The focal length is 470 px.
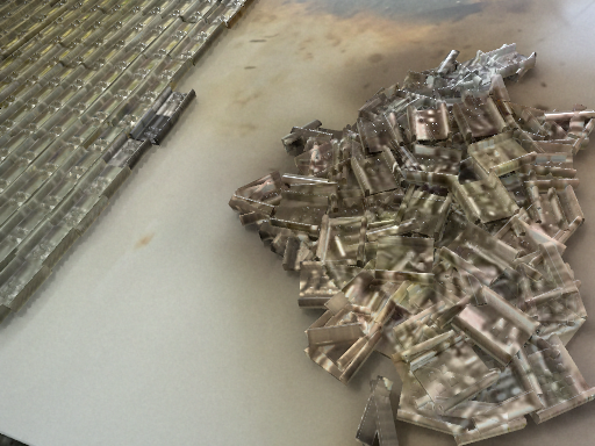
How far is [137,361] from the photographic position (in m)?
0.128

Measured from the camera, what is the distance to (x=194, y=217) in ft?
0.514

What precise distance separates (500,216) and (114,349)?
0.115m

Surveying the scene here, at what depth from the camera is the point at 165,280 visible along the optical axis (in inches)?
5.62

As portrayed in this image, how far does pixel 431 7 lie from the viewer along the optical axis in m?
0.215

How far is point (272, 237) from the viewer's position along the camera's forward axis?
5.71 inches

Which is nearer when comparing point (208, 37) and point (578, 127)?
point (578, 127)

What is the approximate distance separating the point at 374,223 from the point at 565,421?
0.219 feet

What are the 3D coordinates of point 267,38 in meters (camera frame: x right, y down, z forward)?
(-0.014, -0.085, 0.218)

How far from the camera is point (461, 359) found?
11.1cm

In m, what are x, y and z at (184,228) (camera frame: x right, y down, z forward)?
(-0.037, 0.002, 0.155)

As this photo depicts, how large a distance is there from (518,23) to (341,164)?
11.1 cm

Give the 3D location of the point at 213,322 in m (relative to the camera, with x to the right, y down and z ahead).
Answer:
(-0.024, 0.028, 0.132)

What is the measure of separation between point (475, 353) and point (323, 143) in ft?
0.281

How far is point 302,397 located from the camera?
4.57 inches

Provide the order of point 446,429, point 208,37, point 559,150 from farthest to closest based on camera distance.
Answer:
1. point 208,37
2. point 559,150
3. point 446,429

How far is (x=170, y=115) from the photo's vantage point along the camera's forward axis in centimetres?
19.0

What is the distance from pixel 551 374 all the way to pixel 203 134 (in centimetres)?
13.9

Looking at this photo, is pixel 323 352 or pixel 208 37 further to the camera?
pixel 208 37

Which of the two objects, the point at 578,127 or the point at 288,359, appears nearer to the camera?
the point at 288,359

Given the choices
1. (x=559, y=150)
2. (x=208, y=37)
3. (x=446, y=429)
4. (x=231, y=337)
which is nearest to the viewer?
(x=446, y=429)

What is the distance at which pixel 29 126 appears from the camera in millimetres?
199

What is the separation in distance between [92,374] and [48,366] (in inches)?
0.56
